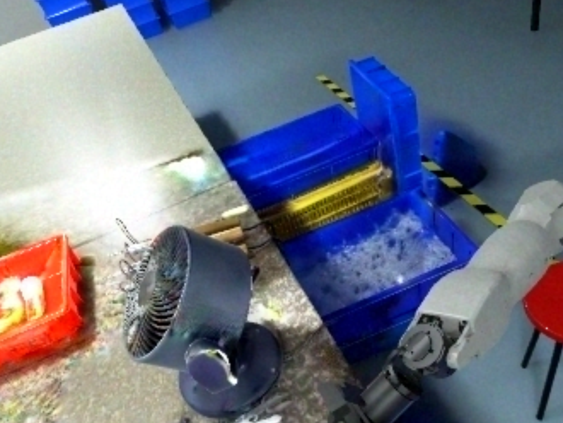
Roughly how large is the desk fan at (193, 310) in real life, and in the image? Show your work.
True size ≈ 28.9 cm
Edges: (138, 264), (277, 380)
Size in the image = √((277 - 138)² + (380 - 264)²) = 181 px
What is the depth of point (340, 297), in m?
1.711
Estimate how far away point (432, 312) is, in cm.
72.0
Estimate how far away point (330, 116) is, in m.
2.281
